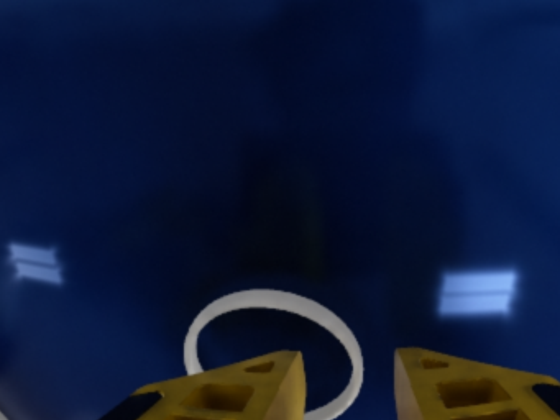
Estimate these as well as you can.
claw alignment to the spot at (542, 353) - 55 mm to the right, 8 mm down
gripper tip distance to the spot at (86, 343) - 82 mm
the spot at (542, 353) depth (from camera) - 98 mm
